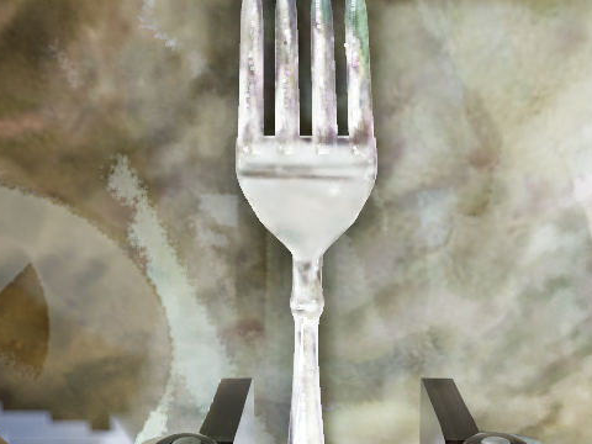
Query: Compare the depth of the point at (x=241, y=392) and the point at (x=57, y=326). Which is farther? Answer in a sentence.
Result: The point at (x=57, y=326) lies farther out.
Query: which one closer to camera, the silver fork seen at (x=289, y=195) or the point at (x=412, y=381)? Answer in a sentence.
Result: The silver fork seen at (x=289, y=195) sits closer.
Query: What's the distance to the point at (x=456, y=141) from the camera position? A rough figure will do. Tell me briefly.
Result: 17 centimeters or so.
